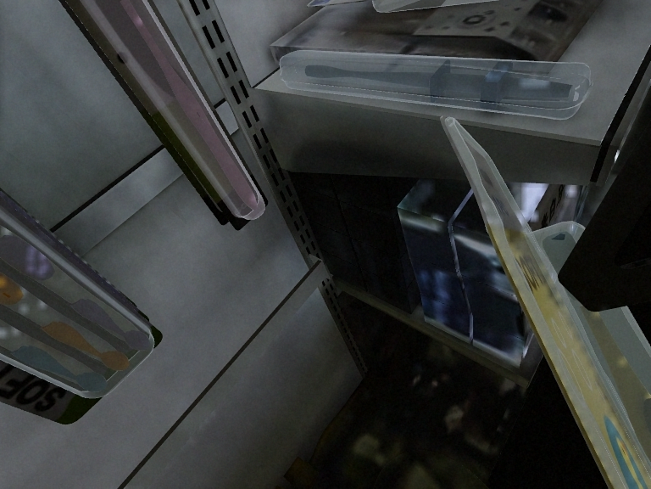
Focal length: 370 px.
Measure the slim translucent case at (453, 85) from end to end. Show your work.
Actual size ≈ 20.6 cm
Edges: (279, 77), (590, 92)
Size in pixels = √((590 − 279)² + (92 − 77)²) = 311 px
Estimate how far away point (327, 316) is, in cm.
59.5
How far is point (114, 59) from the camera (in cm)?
19.9
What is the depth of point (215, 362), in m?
0.437
